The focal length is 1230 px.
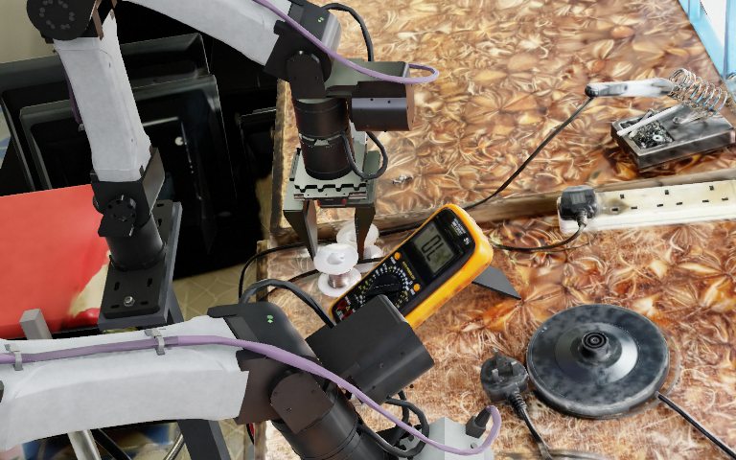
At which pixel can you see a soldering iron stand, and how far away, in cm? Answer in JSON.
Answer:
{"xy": [701, 116], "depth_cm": 151.0}

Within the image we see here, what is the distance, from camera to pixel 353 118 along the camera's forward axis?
50.92 inches

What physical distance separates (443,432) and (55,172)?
223.8cm

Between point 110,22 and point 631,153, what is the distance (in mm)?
629

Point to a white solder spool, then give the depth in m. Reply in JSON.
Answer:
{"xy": [334, 276], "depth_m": 1.400}

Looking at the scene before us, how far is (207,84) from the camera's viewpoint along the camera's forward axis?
3012 mm

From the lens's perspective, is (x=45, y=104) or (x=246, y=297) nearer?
(x=246, y=297)

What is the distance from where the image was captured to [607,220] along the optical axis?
1422mm

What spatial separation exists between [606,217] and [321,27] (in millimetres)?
408

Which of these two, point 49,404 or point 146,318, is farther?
point 146,318

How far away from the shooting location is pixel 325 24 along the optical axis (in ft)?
4.14

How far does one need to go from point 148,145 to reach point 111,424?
2.107ft

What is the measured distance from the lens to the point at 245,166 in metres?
3.24

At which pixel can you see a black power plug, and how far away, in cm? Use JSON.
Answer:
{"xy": [502, 379], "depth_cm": 126.4}

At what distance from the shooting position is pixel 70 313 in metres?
1.95

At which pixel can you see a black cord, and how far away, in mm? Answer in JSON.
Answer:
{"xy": [473, 206], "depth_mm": 1462}

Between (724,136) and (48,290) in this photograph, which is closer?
(724,136)

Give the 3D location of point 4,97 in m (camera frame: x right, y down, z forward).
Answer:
(-0.913, -0.333, 3.098)

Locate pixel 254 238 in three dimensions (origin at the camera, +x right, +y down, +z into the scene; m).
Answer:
(-0.292, 0.021, 3.179)

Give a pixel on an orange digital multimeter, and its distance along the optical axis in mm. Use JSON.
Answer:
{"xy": [457, 260], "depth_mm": 1287}

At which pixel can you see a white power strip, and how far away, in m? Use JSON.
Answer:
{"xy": [714, 202], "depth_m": 1.410}

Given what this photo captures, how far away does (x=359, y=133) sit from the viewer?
1410 millimetres

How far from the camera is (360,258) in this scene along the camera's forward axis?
1400mm
